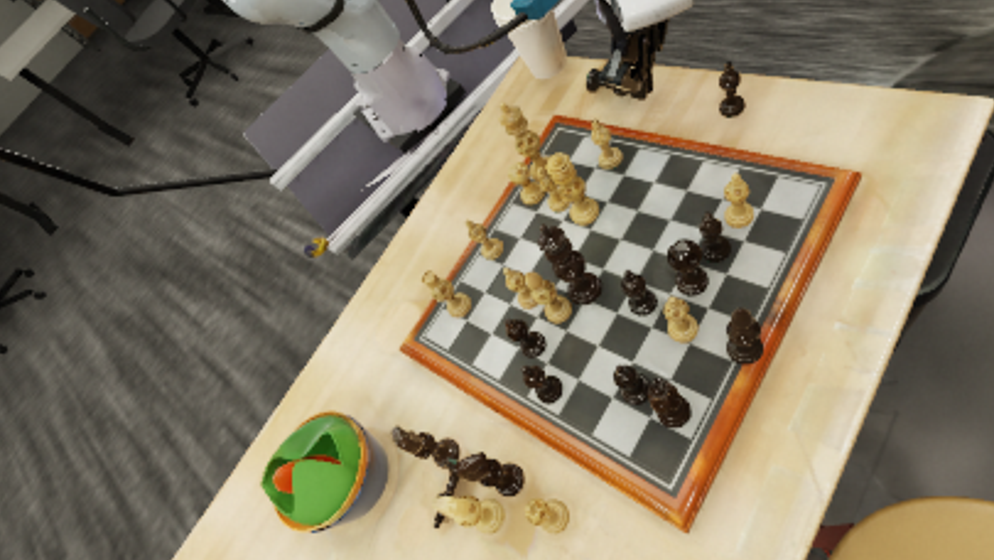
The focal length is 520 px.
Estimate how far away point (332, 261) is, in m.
2.332
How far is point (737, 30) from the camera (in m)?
1.995
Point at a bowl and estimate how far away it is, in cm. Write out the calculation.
Position in the image: (332, 485)
Opposite edges: (277, 509), (355, 431)
Size in the image = √((355 - 277)² + (509 - 431)²) = 110 px
True size ≈ 11.8 cm
Depth = focal length · true size / size in the image = 520 · 11.8 / 110 = 55.8 cm
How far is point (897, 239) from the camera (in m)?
0.481
